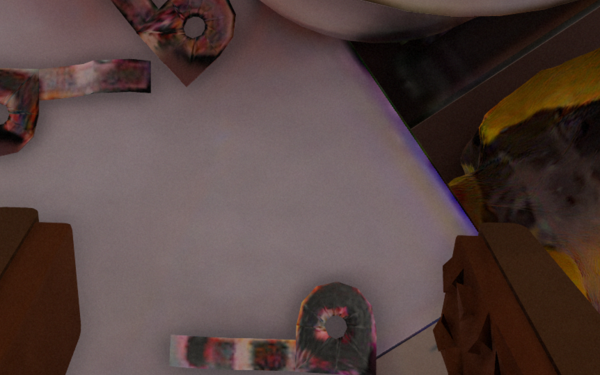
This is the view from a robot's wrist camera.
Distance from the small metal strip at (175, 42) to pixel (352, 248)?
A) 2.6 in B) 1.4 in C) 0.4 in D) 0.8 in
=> B
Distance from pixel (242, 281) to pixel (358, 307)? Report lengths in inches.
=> 0.6 in
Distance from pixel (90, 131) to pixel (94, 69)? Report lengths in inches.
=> 0.4 in
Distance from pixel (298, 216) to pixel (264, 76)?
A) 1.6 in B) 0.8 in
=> B
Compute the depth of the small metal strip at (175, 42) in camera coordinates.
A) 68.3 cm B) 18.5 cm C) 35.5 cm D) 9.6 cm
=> D
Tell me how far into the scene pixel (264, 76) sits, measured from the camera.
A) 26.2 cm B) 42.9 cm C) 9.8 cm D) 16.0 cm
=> C
